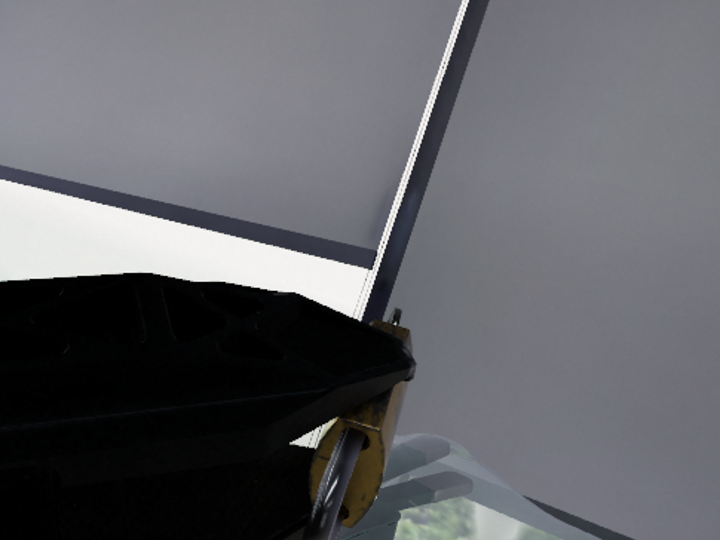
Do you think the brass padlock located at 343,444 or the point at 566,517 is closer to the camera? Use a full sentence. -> Comparing the brass padlock located at 343,444 and the point at 566,517, the smaller distance from the camera belongs to the brass padlock located at 343,444.
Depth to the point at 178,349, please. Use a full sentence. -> The point at 178,349 lies at roughly 3.6 in from the camera.
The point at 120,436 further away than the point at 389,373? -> no
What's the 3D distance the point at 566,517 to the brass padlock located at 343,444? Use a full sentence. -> The segment joining the point at 566,517 and the brass padlock located at 343,444 has a length of 36.7 in.
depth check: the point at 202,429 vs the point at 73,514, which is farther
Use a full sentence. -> From the camera's viewpoint, the farther of the point at 202,429 and the point at 73,514 is the point at 73,514.
